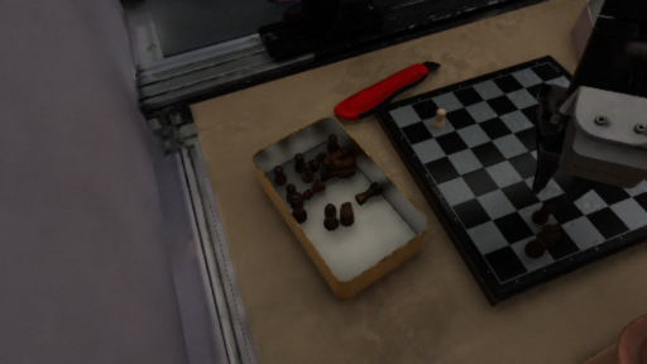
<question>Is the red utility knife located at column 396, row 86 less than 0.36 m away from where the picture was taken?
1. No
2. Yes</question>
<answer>1. No</answer>
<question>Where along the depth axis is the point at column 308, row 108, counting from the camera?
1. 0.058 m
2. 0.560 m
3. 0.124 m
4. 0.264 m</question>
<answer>2. 0.560 m</answer>
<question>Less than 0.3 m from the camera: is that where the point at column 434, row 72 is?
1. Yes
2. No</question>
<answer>2. No</answer>
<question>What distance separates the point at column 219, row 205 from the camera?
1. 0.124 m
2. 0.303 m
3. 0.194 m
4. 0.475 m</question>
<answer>4. 0.475 m</answer>
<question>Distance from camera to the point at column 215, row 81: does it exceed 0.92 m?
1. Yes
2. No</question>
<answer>2. No</answer>
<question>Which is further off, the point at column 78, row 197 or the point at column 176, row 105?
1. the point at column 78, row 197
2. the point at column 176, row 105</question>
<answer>2. the point at column 176, row 105</answer>
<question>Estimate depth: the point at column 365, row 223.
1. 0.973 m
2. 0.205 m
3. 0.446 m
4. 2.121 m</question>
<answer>3. 0.446 m</answer>
